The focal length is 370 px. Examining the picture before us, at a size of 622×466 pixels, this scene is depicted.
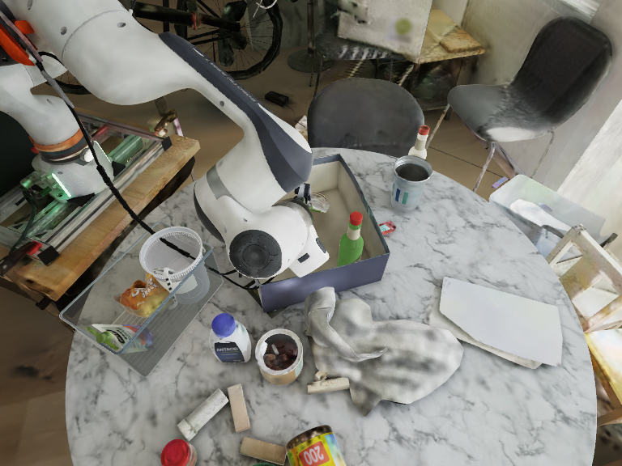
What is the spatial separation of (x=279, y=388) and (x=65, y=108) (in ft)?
2.59

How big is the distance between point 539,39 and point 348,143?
3.588ft

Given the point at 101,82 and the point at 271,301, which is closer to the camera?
the point at 101,82

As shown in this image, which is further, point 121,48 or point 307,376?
point 307,376

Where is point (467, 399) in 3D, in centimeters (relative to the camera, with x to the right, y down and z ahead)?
(28.4, 30.2, 67.3)

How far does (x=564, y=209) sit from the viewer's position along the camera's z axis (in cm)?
169.9

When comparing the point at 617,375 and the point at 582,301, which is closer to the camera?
the point at 617,375

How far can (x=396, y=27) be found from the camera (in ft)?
6.48

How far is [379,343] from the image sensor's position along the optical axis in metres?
0.69

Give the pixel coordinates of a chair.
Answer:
(566, 57)

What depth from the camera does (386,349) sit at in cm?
66.6

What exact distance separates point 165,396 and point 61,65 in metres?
0.72

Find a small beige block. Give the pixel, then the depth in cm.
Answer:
(238, 413), 64.8 cm

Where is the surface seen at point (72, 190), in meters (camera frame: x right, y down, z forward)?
(-0.623, -0.111, 0.969)

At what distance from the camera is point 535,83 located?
1.75 m

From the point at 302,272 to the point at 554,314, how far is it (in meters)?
0.54

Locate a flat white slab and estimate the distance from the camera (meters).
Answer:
(483,312), 0.766 meters

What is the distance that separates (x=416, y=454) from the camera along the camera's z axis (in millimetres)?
619

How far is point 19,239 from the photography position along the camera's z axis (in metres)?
0.90

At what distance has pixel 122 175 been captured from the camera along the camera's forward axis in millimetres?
1047
